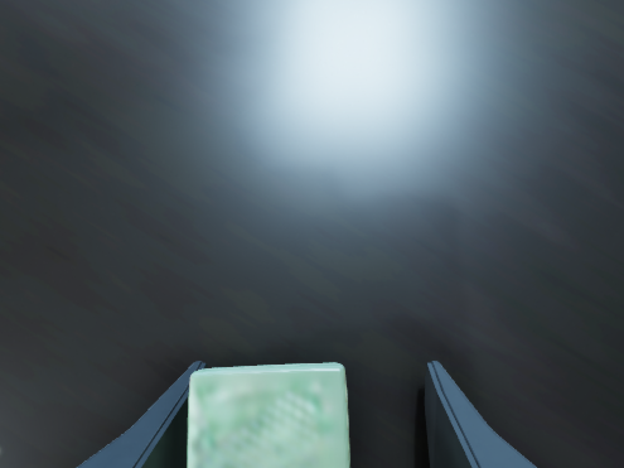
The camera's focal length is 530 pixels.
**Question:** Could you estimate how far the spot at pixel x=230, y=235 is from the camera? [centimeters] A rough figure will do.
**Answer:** 14

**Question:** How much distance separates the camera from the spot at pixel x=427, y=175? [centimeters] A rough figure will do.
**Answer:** 14

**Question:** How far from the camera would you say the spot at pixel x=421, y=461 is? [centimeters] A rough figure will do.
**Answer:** 12

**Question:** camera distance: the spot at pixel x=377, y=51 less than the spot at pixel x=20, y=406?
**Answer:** No.

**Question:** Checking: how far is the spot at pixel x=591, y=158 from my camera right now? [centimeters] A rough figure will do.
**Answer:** 14

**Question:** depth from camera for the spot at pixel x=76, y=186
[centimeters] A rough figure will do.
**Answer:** 14

